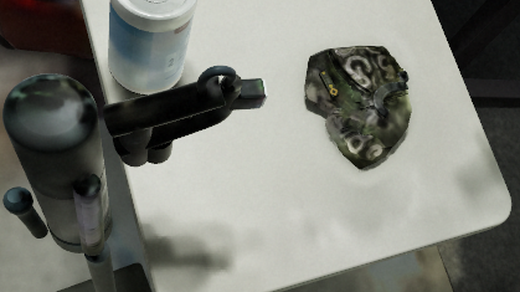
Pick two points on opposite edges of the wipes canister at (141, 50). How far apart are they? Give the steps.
Physical span ≈ 10.4 cm
Edges: (107, 44), (184, 58)
Span in pixels = √((184 − 107)² + (58 − 44)²) = 78 px
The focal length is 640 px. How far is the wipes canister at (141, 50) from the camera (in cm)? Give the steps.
Distance = focal length × physical span ÷ span in pixels = 640 × 10.4 ÷ 78 = 85.3 cm
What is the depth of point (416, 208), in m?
1.04
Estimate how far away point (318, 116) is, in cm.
103.3
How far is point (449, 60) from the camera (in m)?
1.16
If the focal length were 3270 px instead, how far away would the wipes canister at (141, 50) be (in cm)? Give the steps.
Distance = focal length × physical span ÷ span in pixels = 3270 × 10.4 ÷ 78 = 436.0 cm
